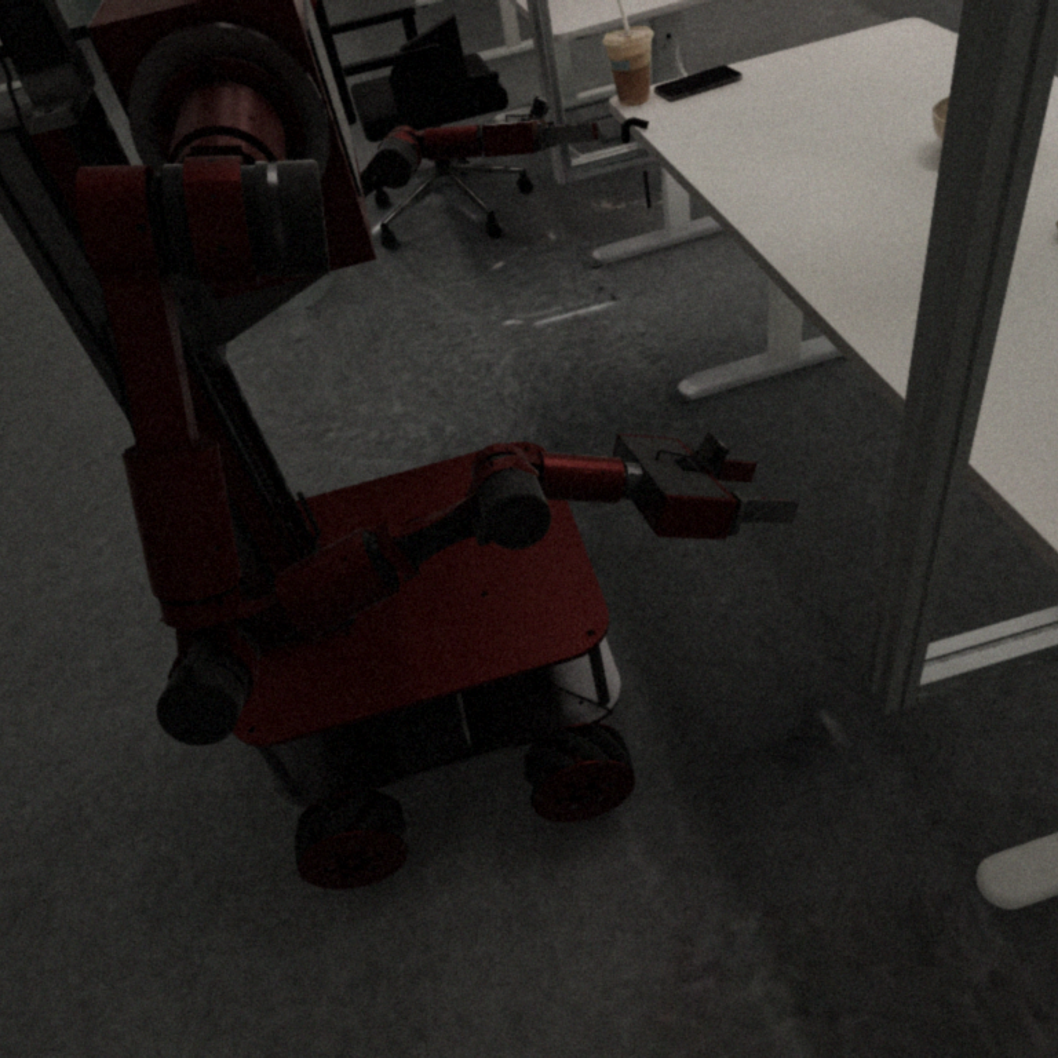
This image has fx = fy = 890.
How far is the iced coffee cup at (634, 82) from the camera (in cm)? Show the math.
Physical span: about 11.1 cm
Endpoints: (629, 47), (638, 104)
Span in the image = sqrt((638 - 629)^2 + (104 - 47)^2) = 58 px
Distance = focal length * physical span / span in the image = 890 * 11.1 / 58 = 170.3 cm
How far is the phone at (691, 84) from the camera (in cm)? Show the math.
Physical span: about 17.2 cm
Endpoints: (658, 95), (736, 71)
Span in the image = sqrt((736 - 658)^2 + (95 - 71)^2) = 82 px
Distance = focal length * physical span / span in the image = 890 * 17.2 / 82 = 186.7 cm
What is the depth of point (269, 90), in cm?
79.3
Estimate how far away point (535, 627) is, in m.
1.377
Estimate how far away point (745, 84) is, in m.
1.806
